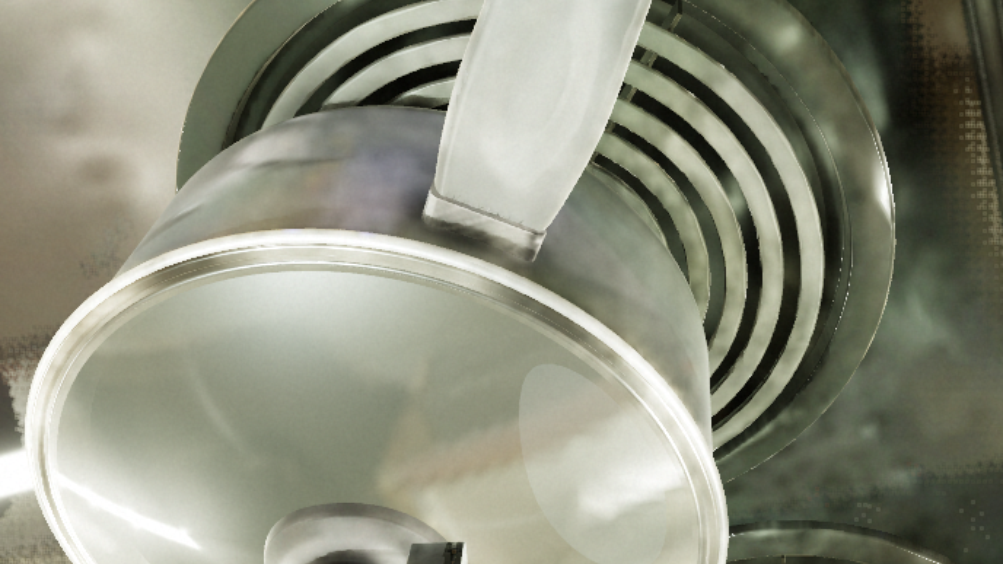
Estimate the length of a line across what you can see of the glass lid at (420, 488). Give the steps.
True size ≈ 18.7 cm
Opposite edges: (30, 430), (719, 533)
Size in the image = √((719 − 30)² + (533 − 430)²) = 697 px
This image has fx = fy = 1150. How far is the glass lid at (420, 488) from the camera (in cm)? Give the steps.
Depth = focal length × true size / size in the image = 1150 × 18.7 / 697 = 30.9 cm
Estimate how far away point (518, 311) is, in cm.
27.1
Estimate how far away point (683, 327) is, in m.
0.329
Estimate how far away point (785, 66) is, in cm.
32.7
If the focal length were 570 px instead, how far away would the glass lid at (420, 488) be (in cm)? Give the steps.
Depth = focal length × true size / size in the image = 570 × 18.7 / 697 = 15.3 cm
